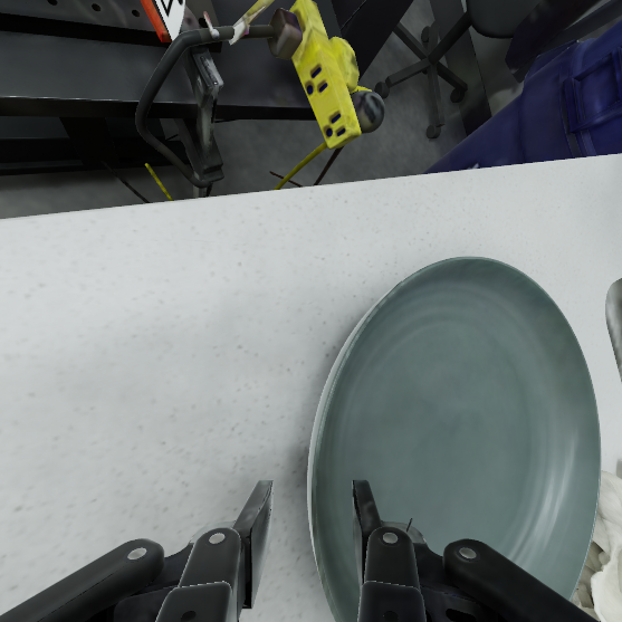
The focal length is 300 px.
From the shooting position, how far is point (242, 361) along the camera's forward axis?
0.526ft

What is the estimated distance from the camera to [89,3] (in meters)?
0.229

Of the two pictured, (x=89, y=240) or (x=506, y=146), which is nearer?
(x=89, y=240)

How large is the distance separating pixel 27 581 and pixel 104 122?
2.759 feet

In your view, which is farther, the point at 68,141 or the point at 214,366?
the point at 68,141

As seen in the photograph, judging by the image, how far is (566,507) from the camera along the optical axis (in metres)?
0.221

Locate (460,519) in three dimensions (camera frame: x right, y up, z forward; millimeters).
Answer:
(104, -144, 198)

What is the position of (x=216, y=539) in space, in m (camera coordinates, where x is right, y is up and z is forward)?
(-0.025, -0.061, 0.080)

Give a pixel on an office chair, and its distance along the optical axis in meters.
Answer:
(491, 10), 0.971 meters

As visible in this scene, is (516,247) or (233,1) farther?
(233,1)

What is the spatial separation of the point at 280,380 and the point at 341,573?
0.104m

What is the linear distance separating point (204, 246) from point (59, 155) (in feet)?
2.931

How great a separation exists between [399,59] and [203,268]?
5.956 ft

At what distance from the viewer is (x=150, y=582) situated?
0.073 metres

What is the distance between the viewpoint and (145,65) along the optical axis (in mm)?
252

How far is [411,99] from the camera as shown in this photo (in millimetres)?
1456

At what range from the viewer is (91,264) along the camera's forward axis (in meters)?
0.140

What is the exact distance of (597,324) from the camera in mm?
311
